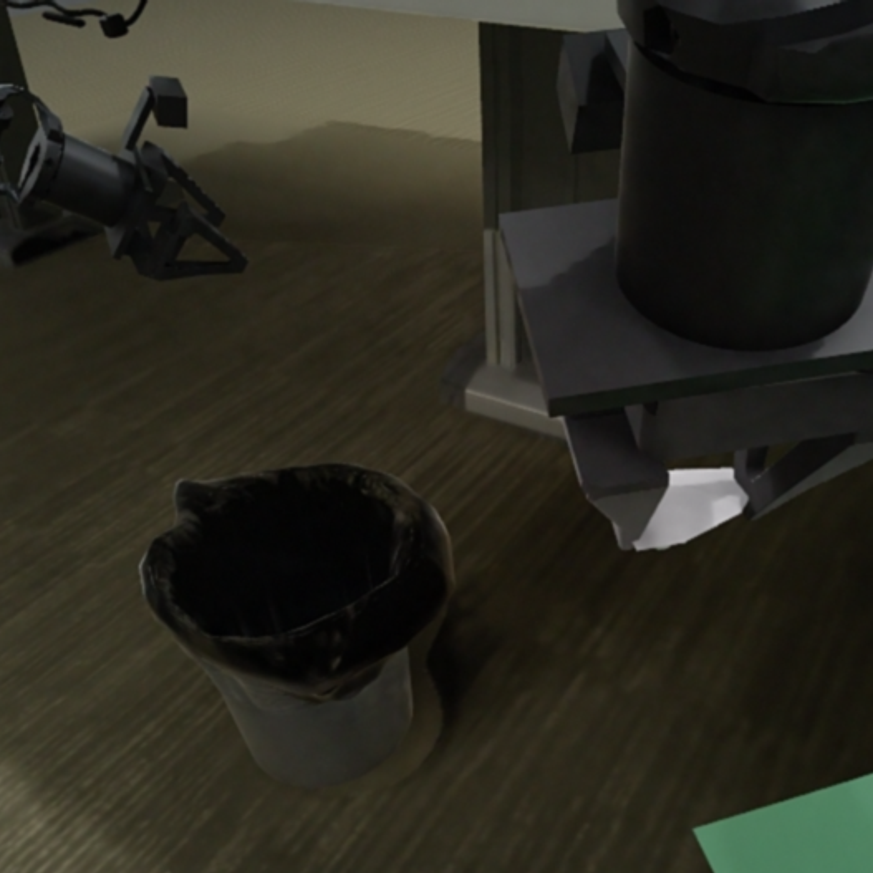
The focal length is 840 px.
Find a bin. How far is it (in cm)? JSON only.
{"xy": [352, 549], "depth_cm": 85.5}
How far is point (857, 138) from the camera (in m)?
0.140
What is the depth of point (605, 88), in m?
0.237
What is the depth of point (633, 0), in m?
0.139
